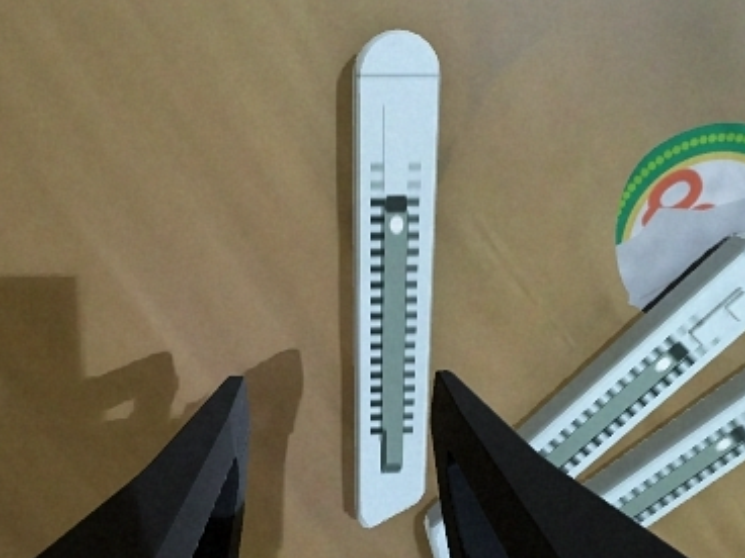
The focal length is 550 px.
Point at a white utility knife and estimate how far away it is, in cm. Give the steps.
Location: (399, 338)
Edges: (396, 30), (396, 513)
Apparent span = 513 - 30 = 483 px
Physical span ≈ 14.7 cm
Depth = focal length × physical span / apparent span = 550 × 14.7 / 483 = 16.7 cm
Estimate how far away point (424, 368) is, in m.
0.166
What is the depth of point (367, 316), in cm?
16.1
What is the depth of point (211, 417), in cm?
8.5
